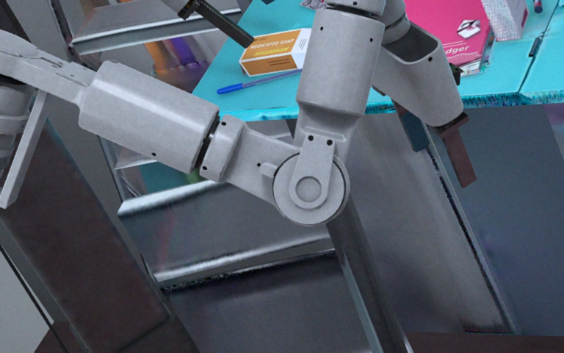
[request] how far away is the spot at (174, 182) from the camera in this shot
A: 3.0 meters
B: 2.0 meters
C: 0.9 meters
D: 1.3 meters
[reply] A
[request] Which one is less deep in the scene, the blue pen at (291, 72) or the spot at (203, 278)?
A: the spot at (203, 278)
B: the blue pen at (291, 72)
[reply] B
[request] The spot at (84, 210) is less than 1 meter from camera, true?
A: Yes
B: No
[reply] B
